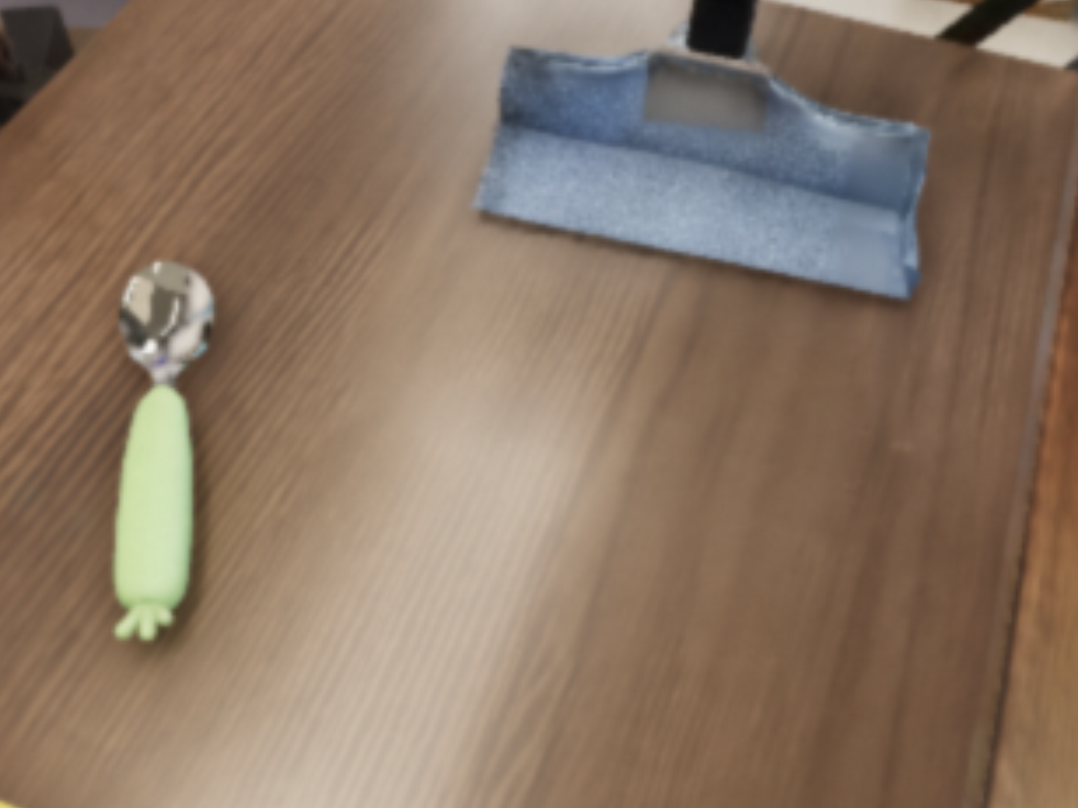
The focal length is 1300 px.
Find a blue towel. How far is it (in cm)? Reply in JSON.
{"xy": [659, 169], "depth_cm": 51.0}
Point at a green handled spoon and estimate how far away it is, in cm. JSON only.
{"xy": [169, 313], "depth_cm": 45.5}
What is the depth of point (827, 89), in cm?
57.5
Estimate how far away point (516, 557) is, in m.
0.414
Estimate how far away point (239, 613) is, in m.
0.393
